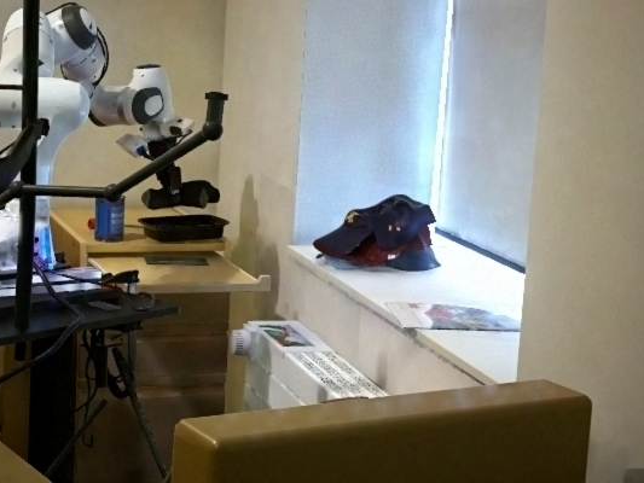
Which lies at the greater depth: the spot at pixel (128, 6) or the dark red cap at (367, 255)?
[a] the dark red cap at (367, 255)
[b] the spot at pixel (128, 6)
[b] the spot at pixel (128, 6)
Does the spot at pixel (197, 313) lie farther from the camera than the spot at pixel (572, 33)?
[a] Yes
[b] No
[a] Yes
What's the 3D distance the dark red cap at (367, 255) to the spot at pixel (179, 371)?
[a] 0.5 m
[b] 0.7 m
[b] 0.7 m
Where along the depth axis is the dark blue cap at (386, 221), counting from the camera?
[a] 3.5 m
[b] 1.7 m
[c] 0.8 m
[a] 3.5 m
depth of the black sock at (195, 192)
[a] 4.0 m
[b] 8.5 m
[a] 4.0 m
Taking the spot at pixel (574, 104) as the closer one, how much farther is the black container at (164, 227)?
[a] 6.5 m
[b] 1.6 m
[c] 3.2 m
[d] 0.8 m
[b] 1.6 m
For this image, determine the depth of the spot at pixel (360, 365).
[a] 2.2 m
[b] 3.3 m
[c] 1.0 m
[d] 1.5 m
[b] 3.3 m
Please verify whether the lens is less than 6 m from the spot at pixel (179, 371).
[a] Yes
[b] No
[a] Yes
